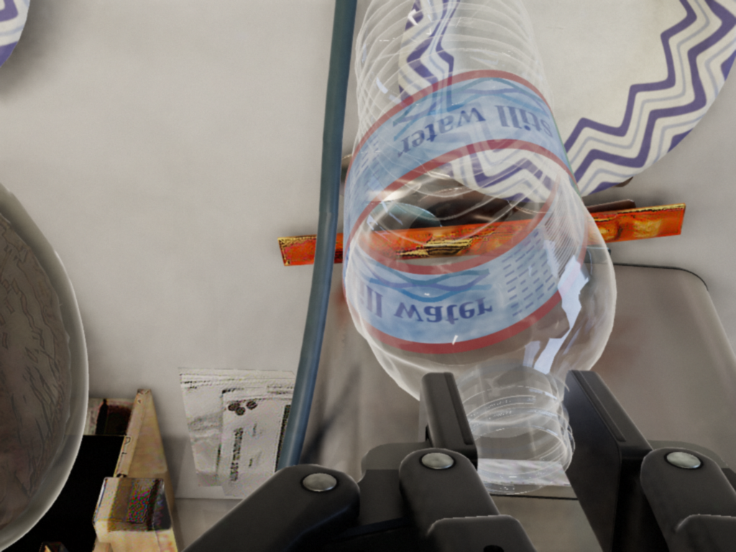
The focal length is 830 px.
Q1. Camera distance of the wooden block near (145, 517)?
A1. 46.1 cm.

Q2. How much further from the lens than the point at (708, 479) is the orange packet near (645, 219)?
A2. 31.1 cm.

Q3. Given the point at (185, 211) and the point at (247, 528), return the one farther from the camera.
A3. The point at (185, 211).

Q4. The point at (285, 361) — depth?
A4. 54.3 cm.

